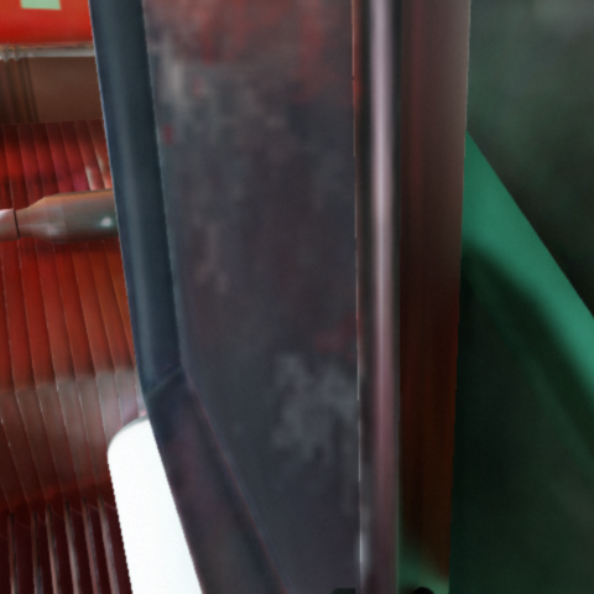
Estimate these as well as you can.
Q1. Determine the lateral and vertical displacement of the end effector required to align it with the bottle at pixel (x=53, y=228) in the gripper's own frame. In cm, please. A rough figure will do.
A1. You'd move 20 centimetres to the left and 4 centimetres down.

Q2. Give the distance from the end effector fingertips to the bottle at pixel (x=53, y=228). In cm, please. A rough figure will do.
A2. Something like 42 centimetres.

